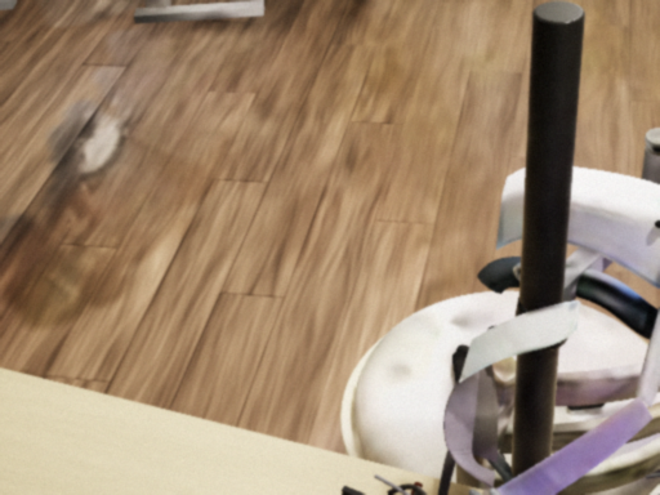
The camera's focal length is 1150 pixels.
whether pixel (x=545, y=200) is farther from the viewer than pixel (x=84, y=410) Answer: Nope
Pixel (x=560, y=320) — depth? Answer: Approx. 0.863 meters
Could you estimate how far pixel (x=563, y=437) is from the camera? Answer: Approx. 1.130 meters
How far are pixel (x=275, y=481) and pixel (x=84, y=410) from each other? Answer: Approx. 0.231 meters
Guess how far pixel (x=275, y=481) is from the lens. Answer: Approx. 1.106 meters
